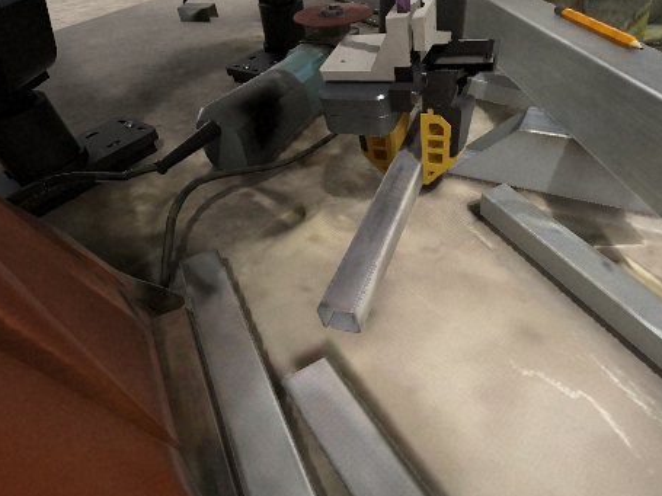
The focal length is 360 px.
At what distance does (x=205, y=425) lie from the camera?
17.8cm

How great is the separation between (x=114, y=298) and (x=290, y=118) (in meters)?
0.242

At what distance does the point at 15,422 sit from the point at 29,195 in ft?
0.445

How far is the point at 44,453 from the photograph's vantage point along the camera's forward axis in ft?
0.320

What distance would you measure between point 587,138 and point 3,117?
0.440 m

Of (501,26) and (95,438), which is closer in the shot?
(95,438)

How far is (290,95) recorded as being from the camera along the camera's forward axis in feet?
1.198

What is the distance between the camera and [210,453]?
6.63 inches

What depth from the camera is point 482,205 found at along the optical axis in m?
0.274

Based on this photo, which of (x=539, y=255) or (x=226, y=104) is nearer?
(x=539, y=255)

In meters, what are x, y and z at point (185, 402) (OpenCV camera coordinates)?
(-0.074, 0.080, 0.187)

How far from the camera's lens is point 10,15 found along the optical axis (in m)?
0.265

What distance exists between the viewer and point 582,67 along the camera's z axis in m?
0.245

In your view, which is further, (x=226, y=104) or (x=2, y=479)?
(x=226, y=104)

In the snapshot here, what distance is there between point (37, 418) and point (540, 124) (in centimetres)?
33.4

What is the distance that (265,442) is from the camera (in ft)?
0.527

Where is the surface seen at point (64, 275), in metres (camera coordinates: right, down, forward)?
(-0.121, 0.013, 0.171)
